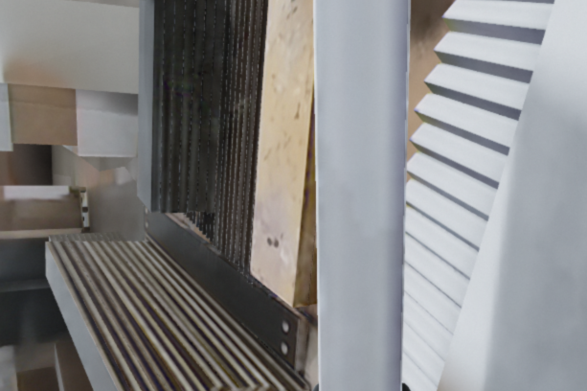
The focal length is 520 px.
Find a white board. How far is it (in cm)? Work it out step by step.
Position in the image: (358, 208)
Opposite edges: (317, 239), (405, 239)
Apparent size = 405 - 317 = 88 px
Actual size ≈ 1.4 cm
Depth = focal length * actual size / apparent size = 520 * 1.4 / 88 = 8.3 cm
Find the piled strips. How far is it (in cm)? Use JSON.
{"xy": [157, 382], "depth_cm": 62.1}
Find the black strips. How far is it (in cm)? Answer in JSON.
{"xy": [181, 207], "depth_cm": 69.1}
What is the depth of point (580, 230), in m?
0.190
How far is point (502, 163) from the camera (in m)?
0.250
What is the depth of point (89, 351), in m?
0.724
